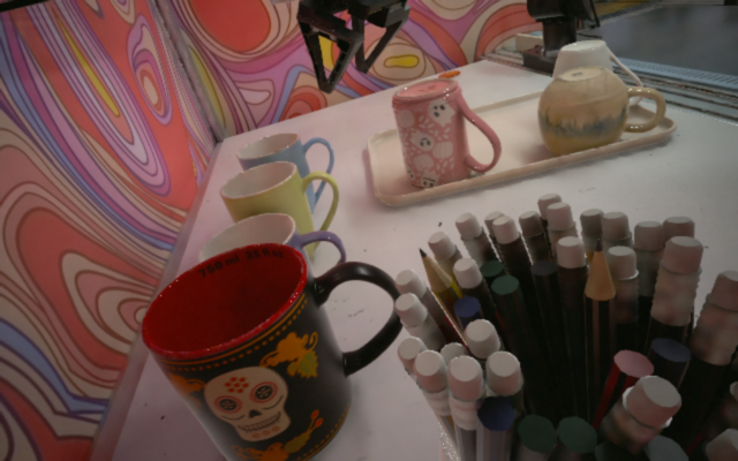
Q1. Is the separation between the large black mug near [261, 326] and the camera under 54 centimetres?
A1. Yes

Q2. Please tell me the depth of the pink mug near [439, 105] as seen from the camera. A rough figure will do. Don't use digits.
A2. Forty-nine centimetres

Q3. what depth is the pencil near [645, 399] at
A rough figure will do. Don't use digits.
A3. Seven centimetres

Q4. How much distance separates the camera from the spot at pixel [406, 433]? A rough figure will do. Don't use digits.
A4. Twenty-seven centimetres

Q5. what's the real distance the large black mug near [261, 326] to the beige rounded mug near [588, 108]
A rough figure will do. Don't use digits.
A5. Forty-five centimetres

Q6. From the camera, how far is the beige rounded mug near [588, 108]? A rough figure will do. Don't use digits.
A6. Forty-nine centimetres

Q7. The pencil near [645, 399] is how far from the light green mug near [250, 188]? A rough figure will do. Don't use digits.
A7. Forty-five centimetres

